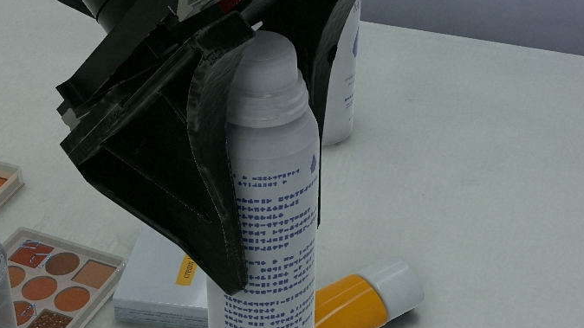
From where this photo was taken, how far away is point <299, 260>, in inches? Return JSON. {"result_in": 15.9}
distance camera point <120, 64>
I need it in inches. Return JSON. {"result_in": 14.2}
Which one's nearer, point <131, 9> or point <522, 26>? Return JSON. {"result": "point <131, 9>"}
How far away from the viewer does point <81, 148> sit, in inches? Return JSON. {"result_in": 14.9}
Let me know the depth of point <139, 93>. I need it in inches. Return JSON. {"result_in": 13.5}
